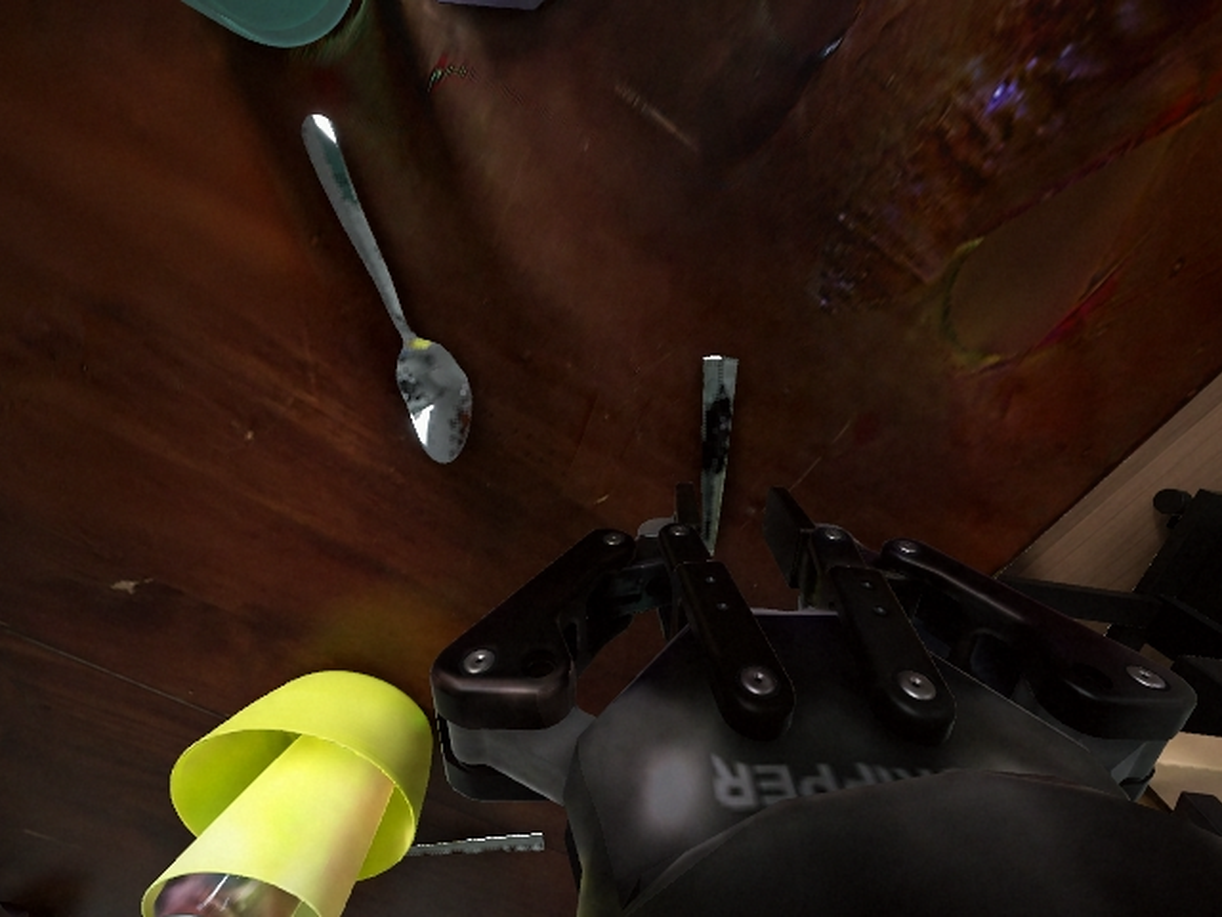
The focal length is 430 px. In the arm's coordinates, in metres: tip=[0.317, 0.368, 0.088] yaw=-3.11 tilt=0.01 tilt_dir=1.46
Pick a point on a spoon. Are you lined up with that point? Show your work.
Spoon: at (443, 396)
Where the gripper would land: (715, 473)
Offset right in the image ≈ -0.125 m
Offset up in the image ≈ 0.029 m
Image right, in the arm's axes = (cos(yaw), sin(yaw)) = (cos(-3.11), sin(-3.11)) = (-1.000, -0.032)
Image up, in the arm's axes = (-sin(yaw), cos(yaw)) = (0.032, -1.000)
Move = offset right * image right + offset up * image up = -0.125 * (-1.000, -0.032) + 0.029 * (0.032, -1.000) = (0.126, -0.025) m
New position = tip + move = (0.317, 0.368) + (0.126, -0.025) = (0.443, 0.343) m
Length of the move = sqrt(0.126^2 + (-0.025)^2) = 0.128 m
Lined up (within 0.02 m)? 0.128 >= 0.02, so no
